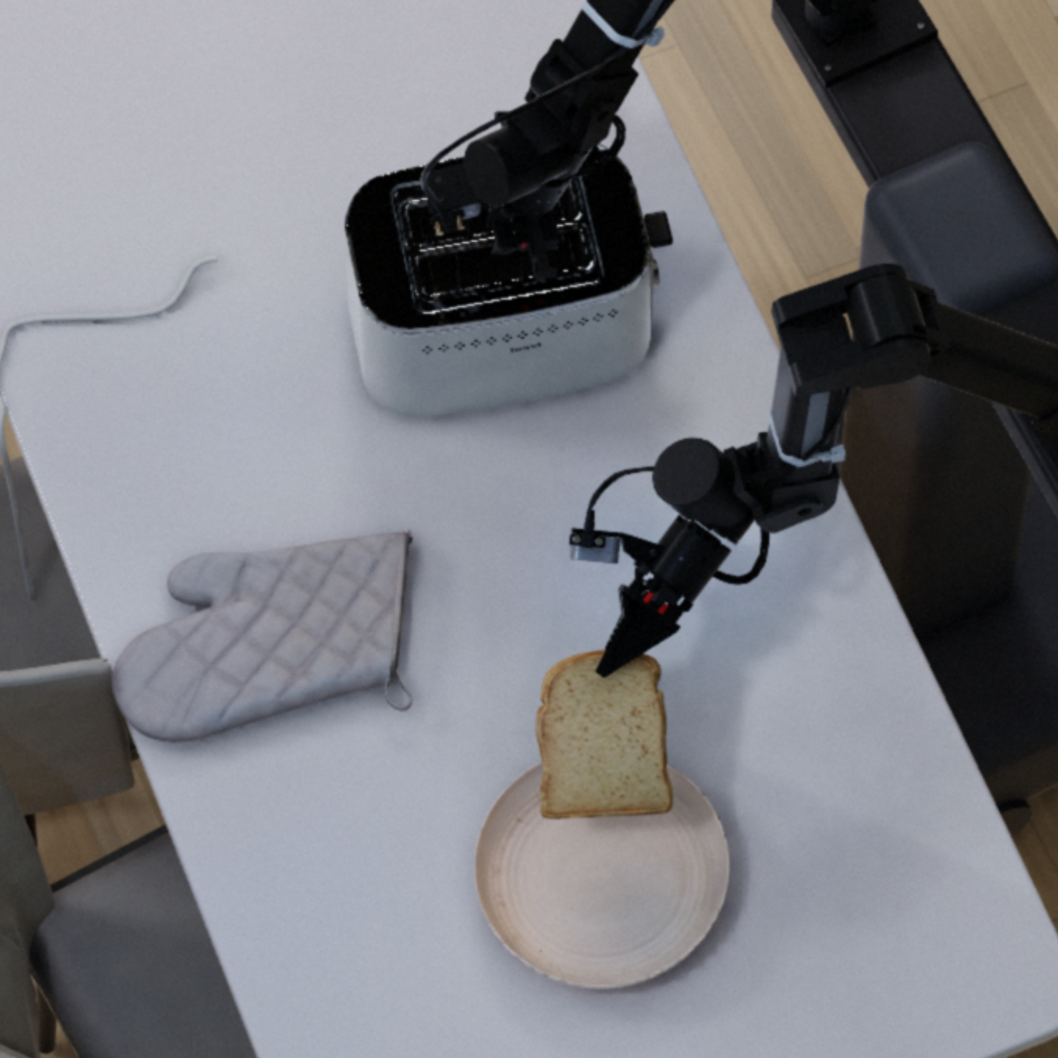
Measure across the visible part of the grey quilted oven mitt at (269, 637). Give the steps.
Real size ≈ 25.7 cm
Edge pixels: (118, 655), (400, 623)
Size in the image = sqrt((400 - 118)^2 + (655 - 623)^2) = 284 px
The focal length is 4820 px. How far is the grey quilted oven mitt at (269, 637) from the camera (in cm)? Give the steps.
Distance from the camera = focal length * real size / size in the image = 4820 * 25.7 / 284 = 436.2 cm
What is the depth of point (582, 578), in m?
4.478
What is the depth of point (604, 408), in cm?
456.7
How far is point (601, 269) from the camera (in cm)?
444.4
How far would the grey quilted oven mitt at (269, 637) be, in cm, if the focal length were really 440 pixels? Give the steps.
Distance from the camera = focal length * real size / size in the image = 440 * 25.7 / 284 = 39.8 cm
